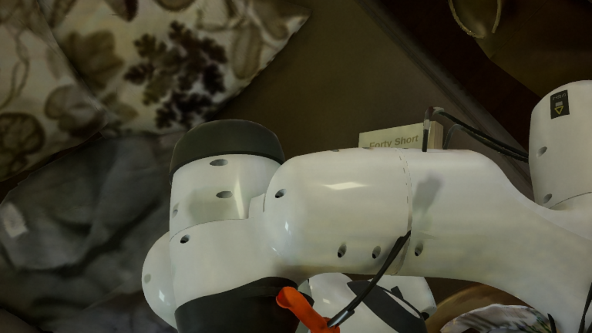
distance camera to the spot at pixel x=82, y=282 = 2.77 metres
depth at the spot at pixel x=111, y=317 = 2.75 metres
depth of the spot at pixel x=338, y=190 = 1.57 metres
the spot at pixel x=283, y=296 camera range = 1.59 metres
